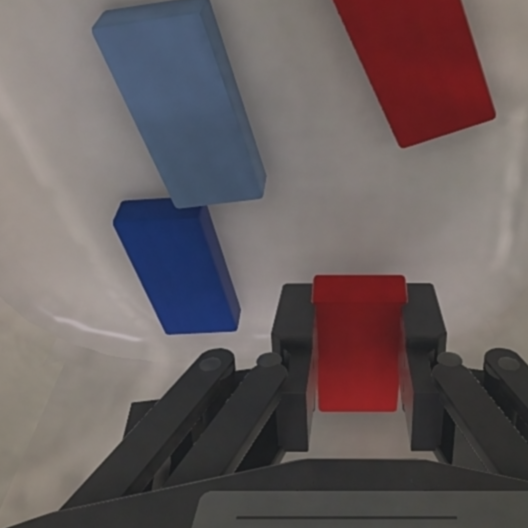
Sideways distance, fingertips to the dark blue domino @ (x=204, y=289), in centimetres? left 3.8 cm
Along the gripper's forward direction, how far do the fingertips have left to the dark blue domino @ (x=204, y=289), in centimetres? 1.3 cm
